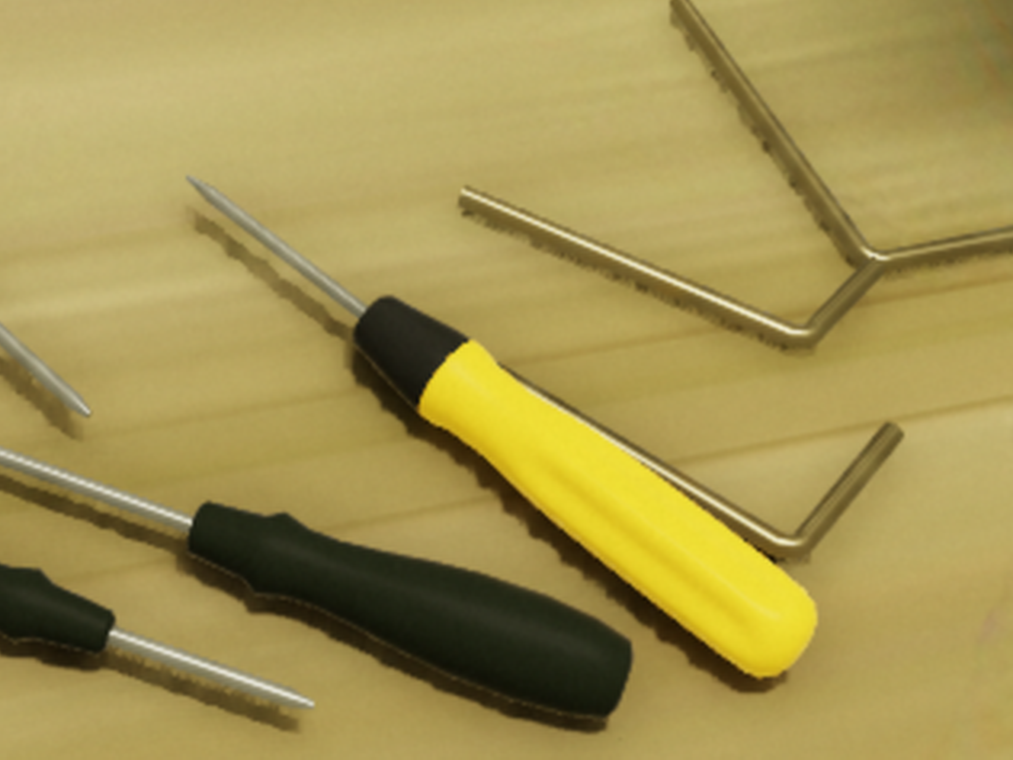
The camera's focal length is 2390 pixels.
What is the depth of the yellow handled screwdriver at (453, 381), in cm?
43.2
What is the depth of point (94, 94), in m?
0.470
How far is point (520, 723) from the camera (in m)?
0.387
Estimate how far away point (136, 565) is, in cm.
39.6
